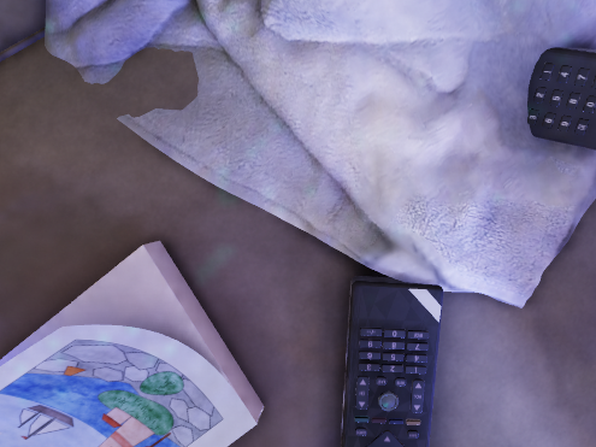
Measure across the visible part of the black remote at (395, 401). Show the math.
Real span ≈ 5.5 cm
Edges: (343, 397), (433, 404)
Apparent span = √((433 − 343)² + (404 − 397)²) = 90 px
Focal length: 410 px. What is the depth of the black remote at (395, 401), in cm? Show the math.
Distance from the camera = focal length × real span ÷ apparent span = 410 × 5.5 ÷ 90 = 25.1 cm
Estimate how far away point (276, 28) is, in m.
0.23
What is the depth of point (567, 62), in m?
0.23
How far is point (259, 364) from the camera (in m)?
0.27
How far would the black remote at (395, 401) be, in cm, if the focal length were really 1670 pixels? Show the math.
Distance from the camera = focal length × real span ÷ apparent span = 1670 × 5.5 ÷ 90 = 102.1 cm
